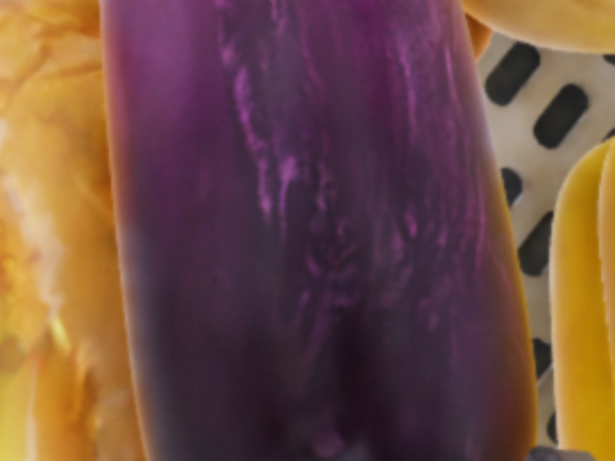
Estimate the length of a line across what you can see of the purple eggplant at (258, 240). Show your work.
Actual span ~ 4.3 cm
Opposite edges: (118, 258), (508, 209)
Apparent span = sqrt((508 - 118)**2 + (258 - 209)**2) = 393 px
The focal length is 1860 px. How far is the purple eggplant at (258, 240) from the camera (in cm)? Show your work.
Distance from the camera = focal length * actual span / apparent span = 1860 * 4.3 / 393 = 20.4 cm
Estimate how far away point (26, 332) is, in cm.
22.9
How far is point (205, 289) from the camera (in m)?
0.195
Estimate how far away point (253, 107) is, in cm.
19.3
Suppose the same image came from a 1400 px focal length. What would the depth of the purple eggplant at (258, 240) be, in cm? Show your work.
Distance from the camera = focal length * actual span / apparent span = 1400 * 4.3 / 393 = 15.3 cm
